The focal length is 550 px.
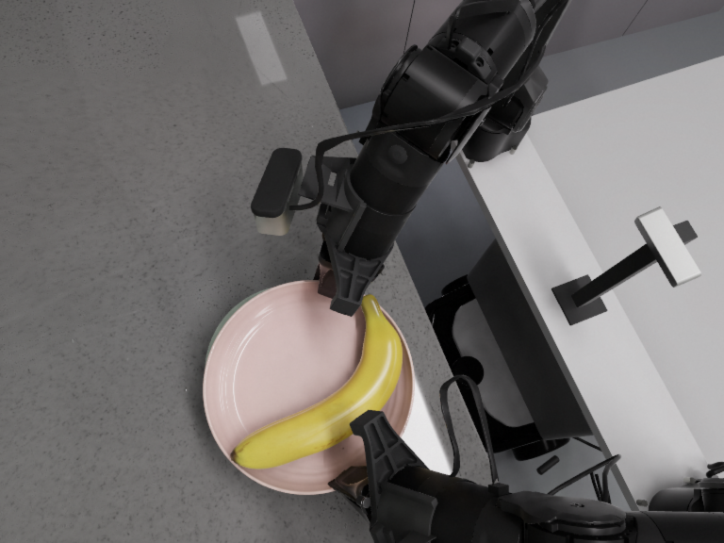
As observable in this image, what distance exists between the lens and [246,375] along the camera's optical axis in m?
0.517

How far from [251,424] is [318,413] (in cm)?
7.4

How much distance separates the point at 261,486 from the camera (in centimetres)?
57.9

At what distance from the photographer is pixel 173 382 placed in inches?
23.97

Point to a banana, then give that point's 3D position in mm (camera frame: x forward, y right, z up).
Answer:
(340,406), at (474, -18, -116)

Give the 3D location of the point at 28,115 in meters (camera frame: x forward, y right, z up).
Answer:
(0.707, -0.427, 0.200)

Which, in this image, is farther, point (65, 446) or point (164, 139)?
point (164, 139)

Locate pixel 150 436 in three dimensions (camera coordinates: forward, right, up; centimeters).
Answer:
(58.9, -22.6, -17.5)

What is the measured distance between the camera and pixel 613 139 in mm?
876

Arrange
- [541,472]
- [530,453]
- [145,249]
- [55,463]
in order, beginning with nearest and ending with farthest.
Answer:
1. [541,472]
2. [55,463]
3. [145,249]
4. [530,453]

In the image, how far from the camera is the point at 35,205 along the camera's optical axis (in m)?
0.667

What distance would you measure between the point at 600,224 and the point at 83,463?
74.5cm

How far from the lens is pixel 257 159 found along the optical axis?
0.708 metres

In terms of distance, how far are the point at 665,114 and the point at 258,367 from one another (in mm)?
782

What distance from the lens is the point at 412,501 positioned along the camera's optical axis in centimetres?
36.6

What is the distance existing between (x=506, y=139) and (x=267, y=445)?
565 mm

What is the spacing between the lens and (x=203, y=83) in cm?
74.0

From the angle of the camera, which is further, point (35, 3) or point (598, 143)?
point (598, 143)
